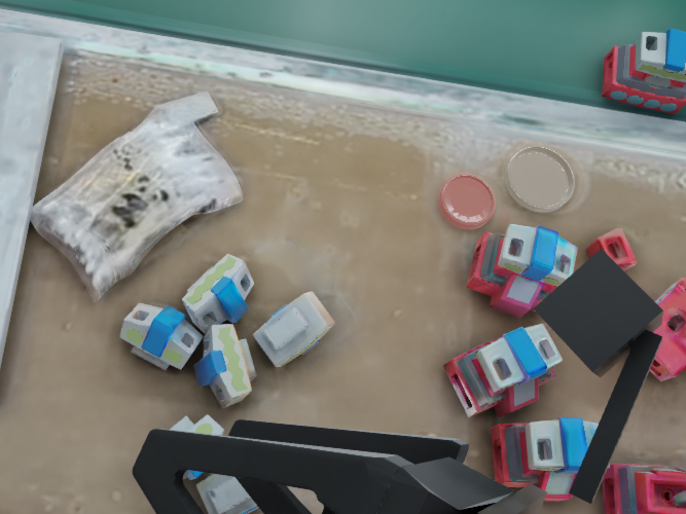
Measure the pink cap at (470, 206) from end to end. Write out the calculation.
Real span ≈ 3.2 cm
Endpoints: (445, 181), (486, 221)
Apparent span = √((486 - 445)² + (221 - 181)²) = 57 px
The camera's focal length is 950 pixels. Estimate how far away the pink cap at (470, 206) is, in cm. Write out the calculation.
Distance from the camera = focal length × real span / apparent span = 950 × 3.2 / 57 = 53.3 cm
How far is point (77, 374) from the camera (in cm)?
47.1
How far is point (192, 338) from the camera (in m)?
0.47
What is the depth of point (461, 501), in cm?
25.1
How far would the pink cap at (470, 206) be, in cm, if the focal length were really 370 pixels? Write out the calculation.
Distance from the camera = focal length × real span / apparent span = 370 × 3.2 / 57 = 20.8 cm
